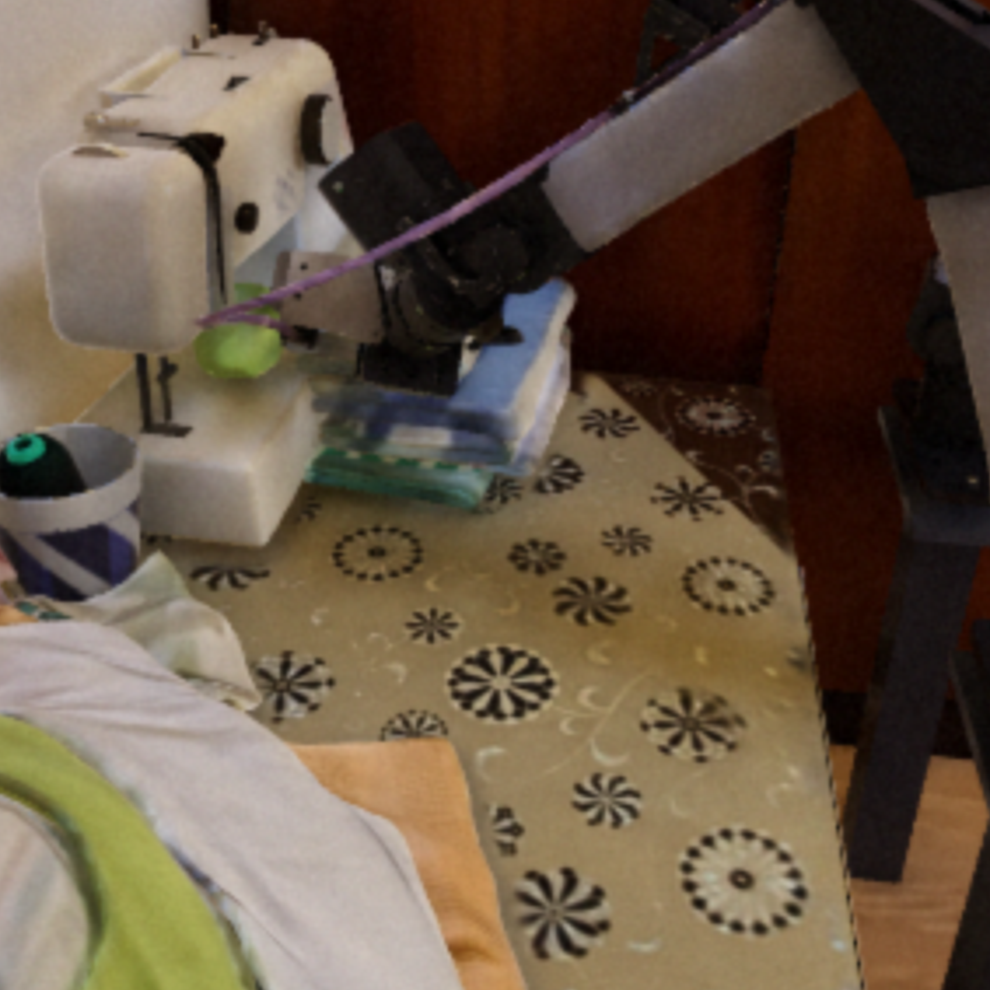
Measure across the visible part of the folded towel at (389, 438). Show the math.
True size ~ 14.9 cm
Endpoints: (322, 431), (514, 453)
Size in pixels = sqrt((514 - 322)**2 + (453 - 431)**2) = 193 px
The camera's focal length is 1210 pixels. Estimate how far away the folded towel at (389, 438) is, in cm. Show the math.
Depth = focal length * true size / size in pixels = 1210 * 14.9 / 193 = 93.4 cm
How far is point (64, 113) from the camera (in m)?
0.866
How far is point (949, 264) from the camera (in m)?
0.595
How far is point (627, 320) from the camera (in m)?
1.180
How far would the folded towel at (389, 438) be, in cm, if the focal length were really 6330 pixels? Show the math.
Depth = focal length * true size / size in pixels = 6330 * 14.9 / 193 = 488.7 cm
